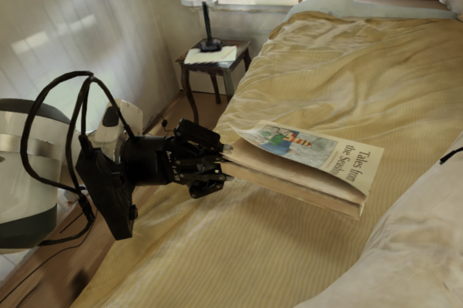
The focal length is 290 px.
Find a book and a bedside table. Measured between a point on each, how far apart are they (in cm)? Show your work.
Book: pixel (279, 162), depth ≈ 39.7 cm
Bedside table: pixel (217, 66), depth ≈ 170.7 cm
Difference across the image ≈ 62.0 cm
Depth difference = 170.7 - 39.7 = 131.0 cm
Distance = sqrt(difference across the image^2 + depth difference^2) = sqrt(62.0^2 + 131.0^2) = 144.9 cm
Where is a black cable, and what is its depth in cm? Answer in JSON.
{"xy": [445, 158], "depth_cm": 48.0}
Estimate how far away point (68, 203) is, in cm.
158.1
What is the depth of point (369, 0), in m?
1.563
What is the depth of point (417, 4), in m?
1.472
